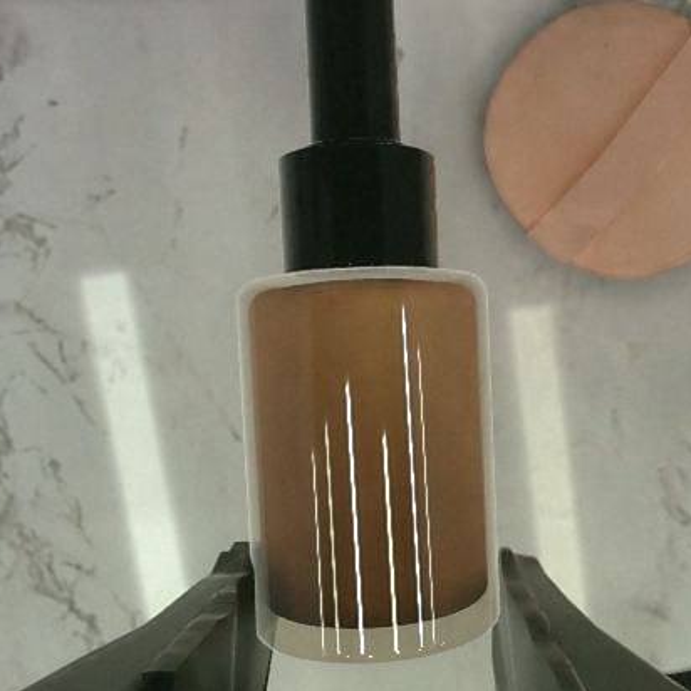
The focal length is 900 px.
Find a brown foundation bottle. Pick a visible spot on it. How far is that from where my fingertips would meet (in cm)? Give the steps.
Where the fingertips would meet: at (379, 536), depth ~ 14.2 cm
Brown foundation bottle: at (371, 550), depth ~ 11.8 cm
Forward = object depth - fingertip depth = 11.8 - 14.2 = -2.4 cm
Right of the fingertips ~ 0.1 cm
Down from the fingertips ~ -0.2 cm
Total distance = sqrt(forward**2 + right**2 + down**2) = sqrt((-2.4)**2 + 0.1**2 + (-0.2)**2) = 2.4 cm
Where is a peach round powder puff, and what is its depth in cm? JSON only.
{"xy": [631, 173], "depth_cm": 20.1}
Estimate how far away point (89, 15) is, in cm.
19.5
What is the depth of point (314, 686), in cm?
22.0
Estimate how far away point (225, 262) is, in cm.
20.5
